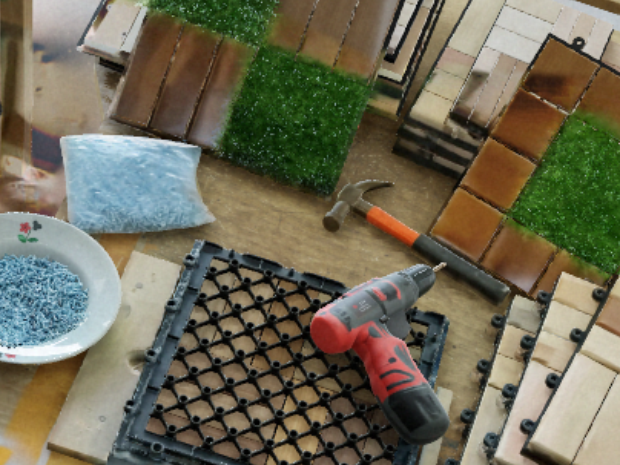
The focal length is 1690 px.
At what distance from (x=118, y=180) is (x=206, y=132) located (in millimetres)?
137

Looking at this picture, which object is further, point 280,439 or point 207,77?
point 207,77

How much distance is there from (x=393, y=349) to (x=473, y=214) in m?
0.277

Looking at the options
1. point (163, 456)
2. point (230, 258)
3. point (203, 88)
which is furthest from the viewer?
point (203, 88)

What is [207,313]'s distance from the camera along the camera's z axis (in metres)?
1.892

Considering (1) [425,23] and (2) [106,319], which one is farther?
(1) [425,23]

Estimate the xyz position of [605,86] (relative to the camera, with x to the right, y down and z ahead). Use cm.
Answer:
(35.2, -17.4, 203.2)

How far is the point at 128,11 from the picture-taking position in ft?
7.115

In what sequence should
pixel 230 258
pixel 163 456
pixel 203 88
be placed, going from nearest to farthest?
pixel 163 456
pixel 230 258
pixel 203 88

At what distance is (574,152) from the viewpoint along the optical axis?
6.661 feet

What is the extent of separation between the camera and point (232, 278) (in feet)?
6.350

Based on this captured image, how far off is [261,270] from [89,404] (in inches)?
10.69

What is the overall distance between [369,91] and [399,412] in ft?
1.515

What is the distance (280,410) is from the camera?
5.935ft

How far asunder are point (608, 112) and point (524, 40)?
22.0 centimetres

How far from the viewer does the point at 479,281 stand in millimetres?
2009

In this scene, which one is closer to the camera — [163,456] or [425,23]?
[163,456]

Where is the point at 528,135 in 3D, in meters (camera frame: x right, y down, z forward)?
(0.263, -0.116, 2.043)

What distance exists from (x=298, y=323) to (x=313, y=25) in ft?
1.318

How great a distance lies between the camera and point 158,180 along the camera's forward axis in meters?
2.014

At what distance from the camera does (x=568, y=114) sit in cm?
212.4

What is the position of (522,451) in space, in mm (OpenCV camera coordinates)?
(219, 226, 1746)

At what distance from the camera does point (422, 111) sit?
2.113 meters
